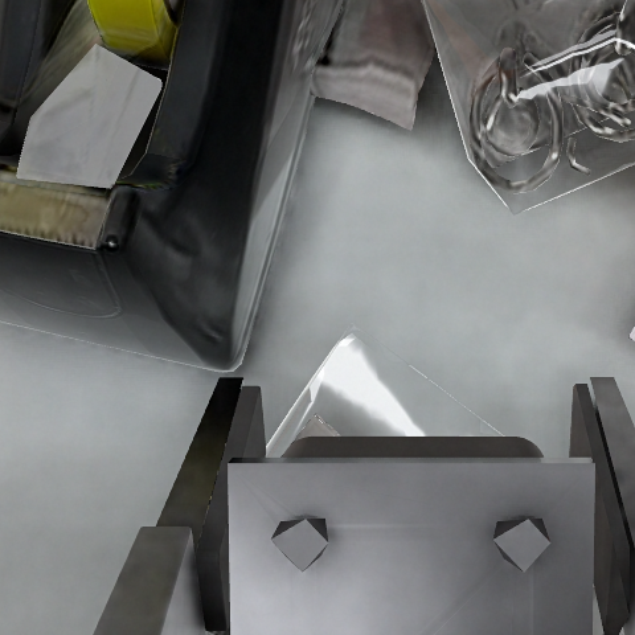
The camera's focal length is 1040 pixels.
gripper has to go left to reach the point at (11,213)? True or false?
true
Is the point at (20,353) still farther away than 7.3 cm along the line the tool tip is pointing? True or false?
false
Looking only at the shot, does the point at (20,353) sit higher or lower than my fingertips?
higher
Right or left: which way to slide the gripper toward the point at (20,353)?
left
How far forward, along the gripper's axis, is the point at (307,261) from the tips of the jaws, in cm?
5.0
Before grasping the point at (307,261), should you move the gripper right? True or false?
false
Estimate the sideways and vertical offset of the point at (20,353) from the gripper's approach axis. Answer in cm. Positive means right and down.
[-8.3, 1.1]
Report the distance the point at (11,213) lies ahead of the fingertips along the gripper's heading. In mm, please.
5
